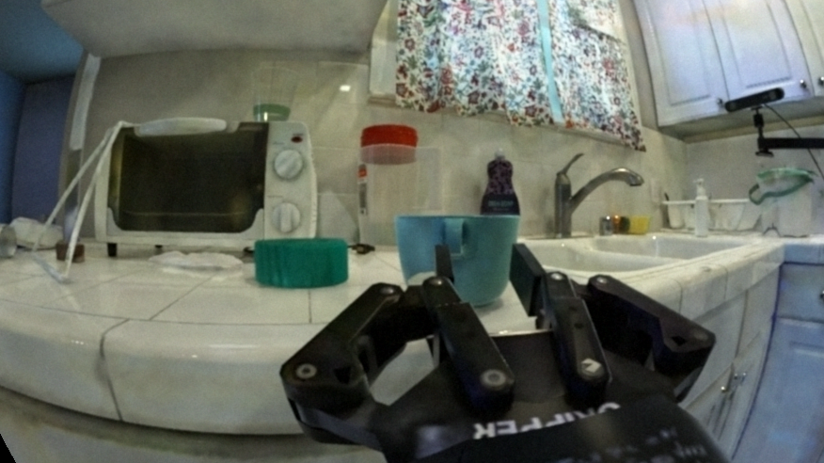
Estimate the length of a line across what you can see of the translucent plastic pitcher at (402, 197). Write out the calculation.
Real size ≈ 16.6 cm
Endpoints: (358, 197), (441, 197)
Size in the image = 441 - 358 = 83 px
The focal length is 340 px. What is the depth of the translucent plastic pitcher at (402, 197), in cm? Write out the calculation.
Depth = focal length × real size / size in the image = 340 × 16.6 / 83 = 68.0 cm
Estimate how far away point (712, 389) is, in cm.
37.5
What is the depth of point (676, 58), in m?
1.102
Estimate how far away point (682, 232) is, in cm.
110.9
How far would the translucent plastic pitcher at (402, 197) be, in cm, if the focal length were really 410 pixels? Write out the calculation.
Depth = focal length × real size / size in the image = 410 × 16.6 / 83 = 82.0 cm
